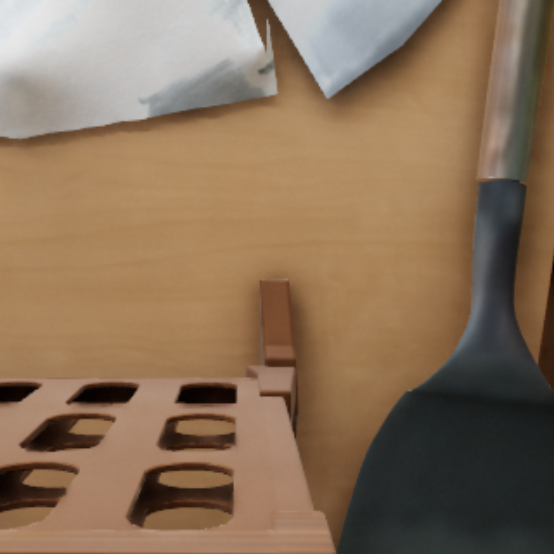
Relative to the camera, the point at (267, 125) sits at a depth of 39.4 cm.
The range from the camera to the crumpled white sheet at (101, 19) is 37.4 cm.
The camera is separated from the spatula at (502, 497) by 38.2 cm.
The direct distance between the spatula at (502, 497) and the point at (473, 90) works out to 16.5 cm.
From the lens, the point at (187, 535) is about 15.9 cm away.
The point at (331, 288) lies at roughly 39.7 cm from the camera.
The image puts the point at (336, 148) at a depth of 39.5 cm.
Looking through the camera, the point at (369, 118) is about 39.6 cm away.
